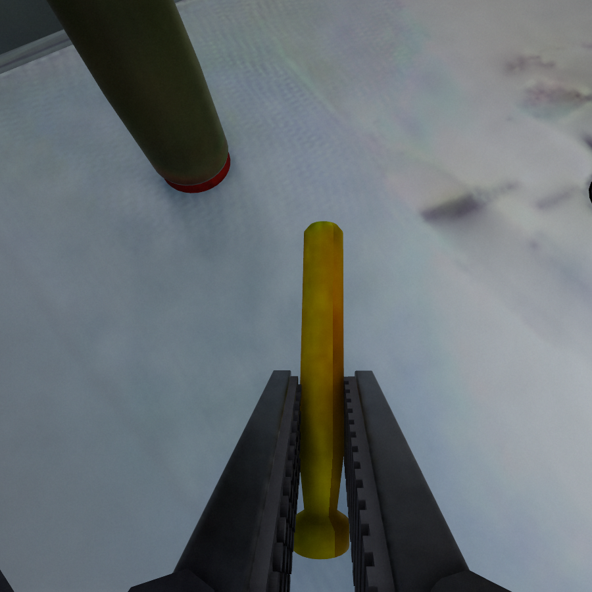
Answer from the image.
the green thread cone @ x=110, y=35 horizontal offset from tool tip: 6.5 centimeters to the left
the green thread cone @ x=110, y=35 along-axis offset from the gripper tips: 3.6 centimeters
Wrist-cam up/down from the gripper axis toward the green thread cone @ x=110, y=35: Up
